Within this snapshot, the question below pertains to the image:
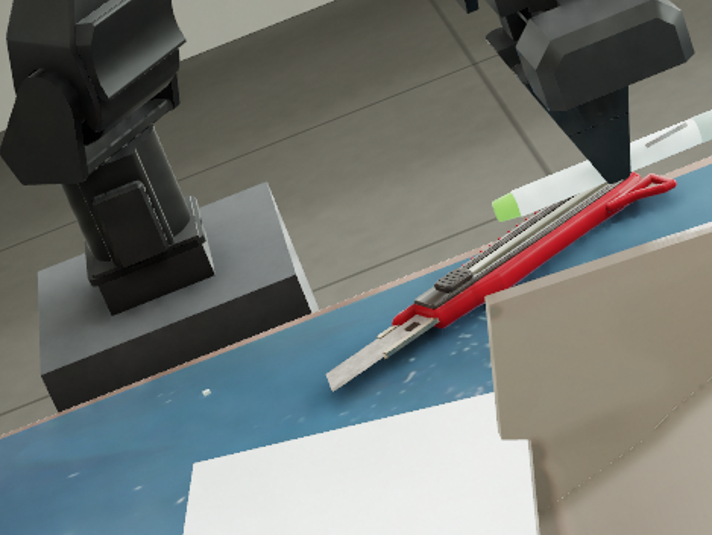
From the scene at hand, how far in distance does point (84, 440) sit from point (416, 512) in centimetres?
26.3

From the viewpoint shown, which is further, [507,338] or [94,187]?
[94,187]

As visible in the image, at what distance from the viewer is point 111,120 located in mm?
1087

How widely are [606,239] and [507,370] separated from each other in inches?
24.42

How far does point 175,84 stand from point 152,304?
0.383 feet

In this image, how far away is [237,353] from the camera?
104.5cm

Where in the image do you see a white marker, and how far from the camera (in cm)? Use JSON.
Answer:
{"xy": [645, 152], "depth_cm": 94.6}

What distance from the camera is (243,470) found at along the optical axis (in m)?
0.864

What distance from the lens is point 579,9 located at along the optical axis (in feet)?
2.798

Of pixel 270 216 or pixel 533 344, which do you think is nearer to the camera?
pixel 533 344

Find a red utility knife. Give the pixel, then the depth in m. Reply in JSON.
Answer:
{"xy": [521, 240], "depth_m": 1.013}

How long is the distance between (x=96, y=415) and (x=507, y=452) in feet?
0.916

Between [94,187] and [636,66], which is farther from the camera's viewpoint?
[94,187]

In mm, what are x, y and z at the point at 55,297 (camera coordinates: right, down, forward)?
(-165, 16, 1194)

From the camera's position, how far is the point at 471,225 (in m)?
2.914

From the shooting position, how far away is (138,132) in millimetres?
1130

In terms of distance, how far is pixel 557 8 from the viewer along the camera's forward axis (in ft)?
2.832

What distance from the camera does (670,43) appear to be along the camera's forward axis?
0.837m

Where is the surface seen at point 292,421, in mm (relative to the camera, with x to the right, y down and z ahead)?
(-28, 68, 963)
